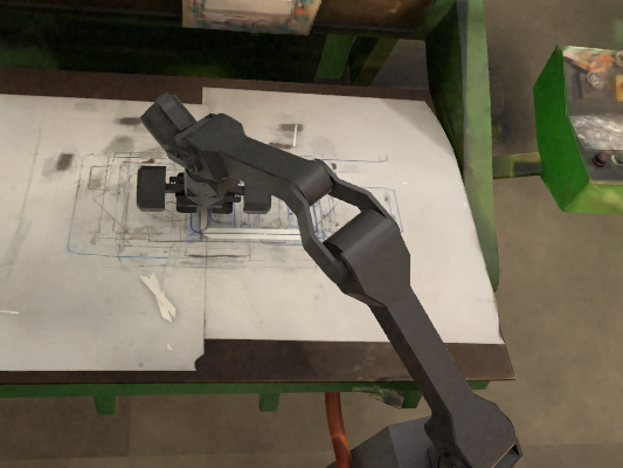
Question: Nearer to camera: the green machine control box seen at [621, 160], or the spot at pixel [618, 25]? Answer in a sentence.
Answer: In this photo, of the green machine control box seen at [621, 160] and the spot at pixel [618, 25], the one closer to the camera is the green machine control box seen at [621, 160].

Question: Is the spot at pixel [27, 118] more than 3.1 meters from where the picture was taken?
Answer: no

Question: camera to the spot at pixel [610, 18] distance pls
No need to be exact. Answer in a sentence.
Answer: In camera coordinates, the spot at pixel [610, 18] has a depth of 2.5 meters.

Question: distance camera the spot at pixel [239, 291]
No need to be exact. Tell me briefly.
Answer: The depth of the spot at pixel [239, 291] is 1.1 meters.

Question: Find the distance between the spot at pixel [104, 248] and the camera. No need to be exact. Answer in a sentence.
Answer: From the lens, the spot at pixel [104, 248] is about 1.1 meters away.

